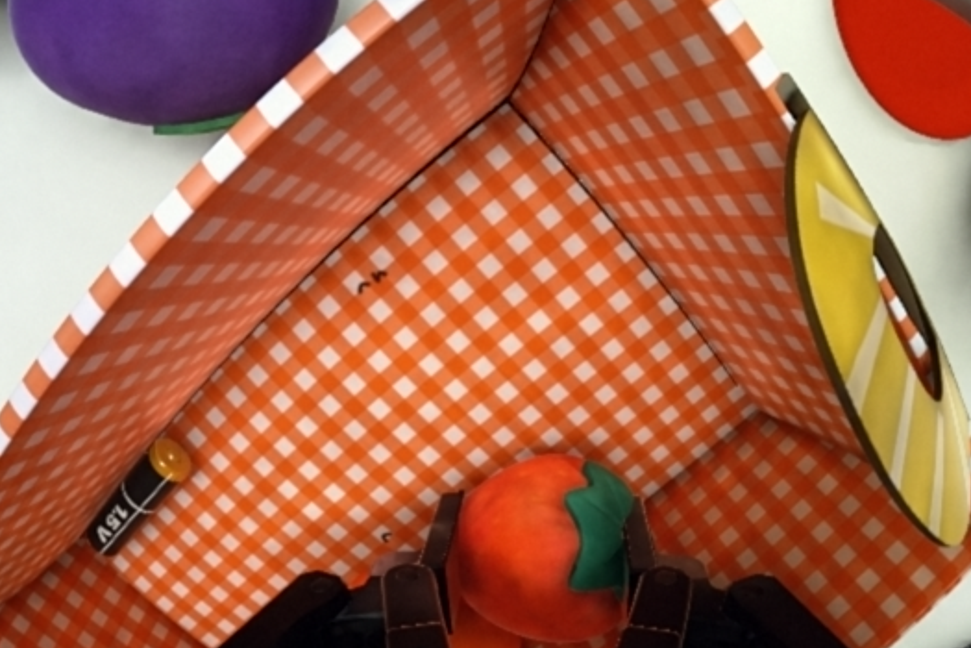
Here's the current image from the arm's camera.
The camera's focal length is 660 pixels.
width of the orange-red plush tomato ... 4 cm
